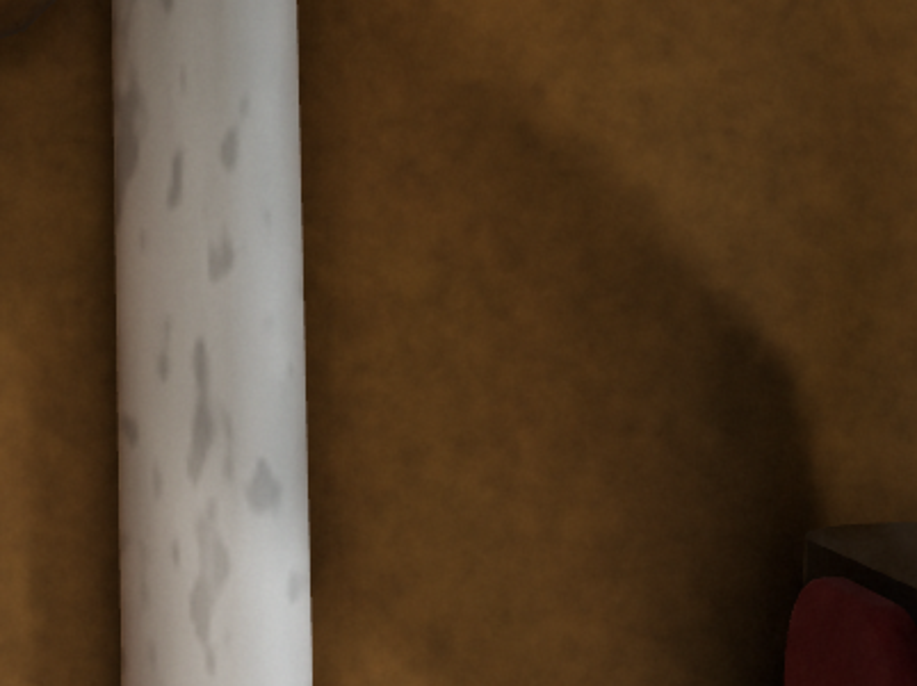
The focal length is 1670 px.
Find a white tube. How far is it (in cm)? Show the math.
Pixel: (185, 51)
Edge pixels: (118, 489), (307, 486)
Apparent size = sqrt((307 - 118)^2 + (489 - 486)^2) = 189 px
Real size ≈ 1.7 cm
Distance = focal length * real size / apparent size = 1670 * 1.7 / 189 = 15.0 cm
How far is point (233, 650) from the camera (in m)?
0.146
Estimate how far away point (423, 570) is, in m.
0.161
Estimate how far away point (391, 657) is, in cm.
16.0
